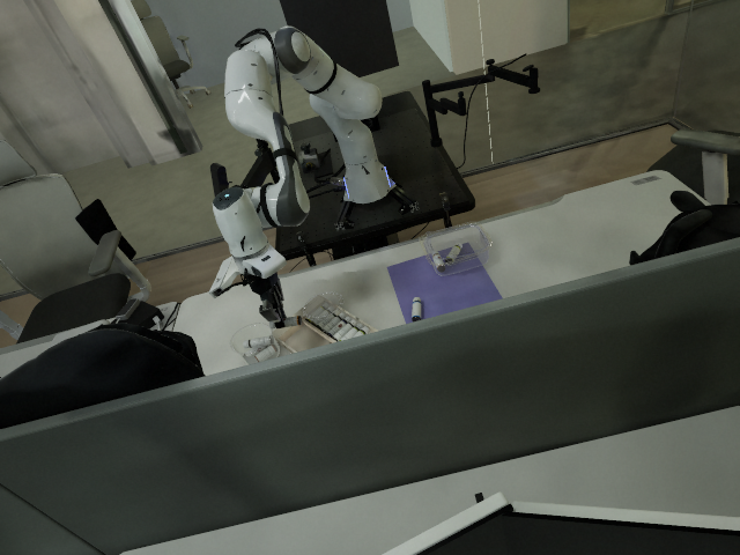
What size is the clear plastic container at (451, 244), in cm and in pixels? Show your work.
Physical size ≈ 18.8 cm
Opposite edges: (425, 256), (491, 240)
Size in pixels = √((491 − 425)² + (256 − 240)²) = 68 px
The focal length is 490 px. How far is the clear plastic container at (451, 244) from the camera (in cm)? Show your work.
Distance from the camera = focal length × physical size ÷ size in pixels = 490 × 18.8 ÷ 68 = 135.5 cm
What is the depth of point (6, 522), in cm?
88.5
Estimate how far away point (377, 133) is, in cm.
217.0
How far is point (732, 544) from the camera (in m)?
0.368
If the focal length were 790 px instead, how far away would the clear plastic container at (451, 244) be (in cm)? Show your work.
Distance from the camera = focal length × physical size ÷ size in pixels = 790 × 18.8 ÷ 68 = 218.4 cm
